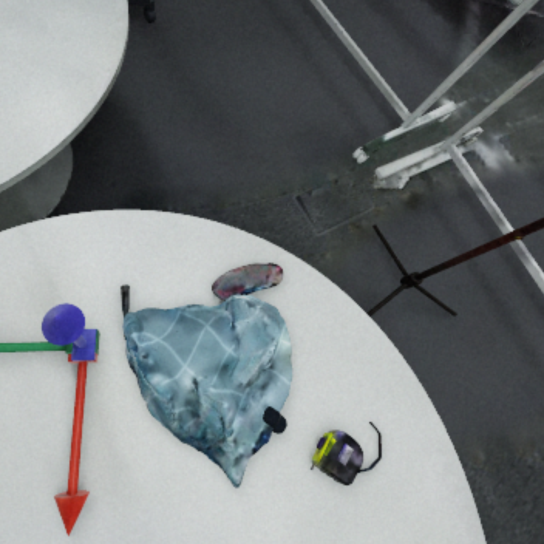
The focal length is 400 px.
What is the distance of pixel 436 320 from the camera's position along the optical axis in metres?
1.776

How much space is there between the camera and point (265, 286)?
0.782m

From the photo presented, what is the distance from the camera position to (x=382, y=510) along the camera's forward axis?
755 millimetres

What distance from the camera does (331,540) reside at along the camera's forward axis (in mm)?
717

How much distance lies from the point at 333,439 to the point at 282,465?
9.6cm

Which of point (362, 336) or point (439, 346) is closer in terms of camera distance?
point (362, 336)

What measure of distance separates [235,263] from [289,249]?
88.5 centimetres

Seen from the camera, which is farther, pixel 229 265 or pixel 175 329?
pixel 229 265

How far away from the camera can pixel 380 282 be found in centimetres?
174.8

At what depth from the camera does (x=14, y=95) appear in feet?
2.399

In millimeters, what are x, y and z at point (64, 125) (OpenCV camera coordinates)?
(-442, -313, 747)

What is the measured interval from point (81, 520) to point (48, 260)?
16.12 inches

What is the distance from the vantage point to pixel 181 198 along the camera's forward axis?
1.572m

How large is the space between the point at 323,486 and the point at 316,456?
5.2 centimetres

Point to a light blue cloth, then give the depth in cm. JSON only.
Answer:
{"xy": [246, 367], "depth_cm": 68.8}

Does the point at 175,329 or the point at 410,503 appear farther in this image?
the point at 410,503

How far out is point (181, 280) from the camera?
74.7 cm

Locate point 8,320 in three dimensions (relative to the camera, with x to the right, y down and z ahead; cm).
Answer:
(-45.3, 7.6, 63.5)
